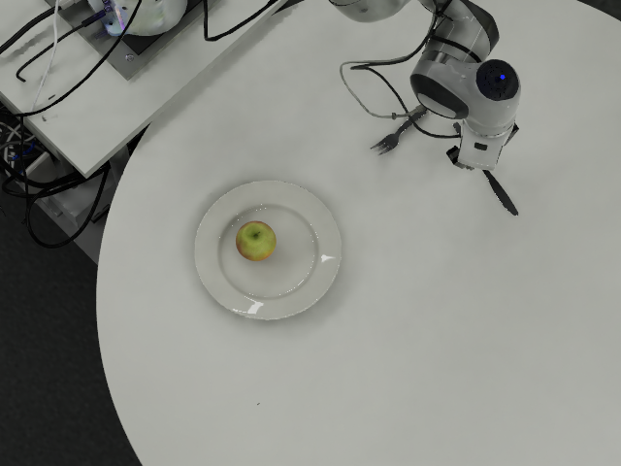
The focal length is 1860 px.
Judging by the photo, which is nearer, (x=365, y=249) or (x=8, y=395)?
(x=365, y=249)

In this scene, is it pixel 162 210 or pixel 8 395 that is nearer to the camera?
pixel 162 210

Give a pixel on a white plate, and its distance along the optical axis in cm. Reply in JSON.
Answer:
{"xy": [279, 288], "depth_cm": 318.8}

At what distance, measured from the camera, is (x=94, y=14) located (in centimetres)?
334.2

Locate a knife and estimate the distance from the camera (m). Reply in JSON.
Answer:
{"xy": [499, 189], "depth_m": 3.252}

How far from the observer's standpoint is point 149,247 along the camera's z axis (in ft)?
10.605

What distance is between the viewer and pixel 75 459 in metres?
3.855

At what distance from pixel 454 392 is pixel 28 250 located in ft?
4.113

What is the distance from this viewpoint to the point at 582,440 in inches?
121.81

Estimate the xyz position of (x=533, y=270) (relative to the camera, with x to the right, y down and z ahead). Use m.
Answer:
(0.384, 0.064, 3.201)

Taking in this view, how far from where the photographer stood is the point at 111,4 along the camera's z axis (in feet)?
10.791

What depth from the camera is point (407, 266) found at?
3209 mm

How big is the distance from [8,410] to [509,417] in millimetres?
1248

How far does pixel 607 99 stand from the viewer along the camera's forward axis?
130.32 inches

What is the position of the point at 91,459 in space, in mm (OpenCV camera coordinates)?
(-454, 470, 3854)

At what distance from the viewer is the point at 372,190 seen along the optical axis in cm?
325.9

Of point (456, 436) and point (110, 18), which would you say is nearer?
point (456, 436)

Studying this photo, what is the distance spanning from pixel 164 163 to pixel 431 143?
0.474 meters

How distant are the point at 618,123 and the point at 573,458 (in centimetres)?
61.5

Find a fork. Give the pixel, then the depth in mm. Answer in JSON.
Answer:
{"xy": [390, 138], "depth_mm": 3290}
